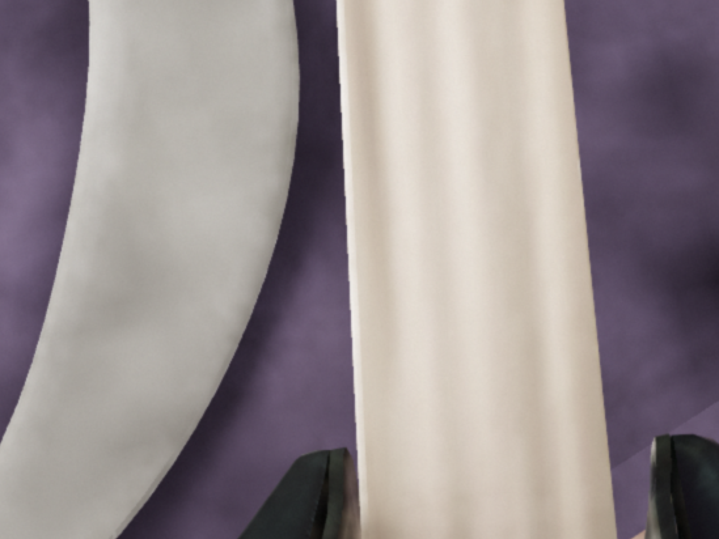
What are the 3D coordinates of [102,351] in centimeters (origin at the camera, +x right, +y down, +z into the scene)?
(-3.3, 1.0, 20.6)

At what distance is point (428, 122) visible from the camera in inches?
3.23

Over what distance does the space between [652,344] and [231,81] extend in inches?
2.55

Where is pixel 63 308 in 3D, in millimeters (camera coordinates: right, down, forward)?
(-38, 5, 204)

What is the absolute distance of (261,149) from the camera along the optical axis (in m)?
0.21

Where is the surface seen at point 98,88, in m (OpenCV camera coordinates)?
(-0.033, -0.023, 0.199)

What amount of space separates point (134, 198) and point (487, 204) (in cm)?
12.5

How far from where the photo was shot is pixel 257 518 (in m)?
0.09

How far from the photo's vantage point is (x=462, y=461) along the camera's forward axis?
87 millimetres

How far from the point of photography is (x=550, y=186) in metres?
0.08

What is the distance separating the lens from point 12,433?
0.676ft

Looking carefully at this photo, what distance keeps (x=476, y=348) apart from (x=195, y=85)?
12.3 cm

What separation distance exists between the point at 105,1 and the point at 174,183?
0.082 feet

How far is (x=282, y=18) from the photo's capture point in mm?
203

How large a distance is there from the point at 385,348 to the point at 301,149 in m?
0.13

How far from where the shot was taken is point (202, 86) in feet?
0.66

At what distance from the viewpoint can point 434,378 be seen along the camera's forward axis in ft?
0.28
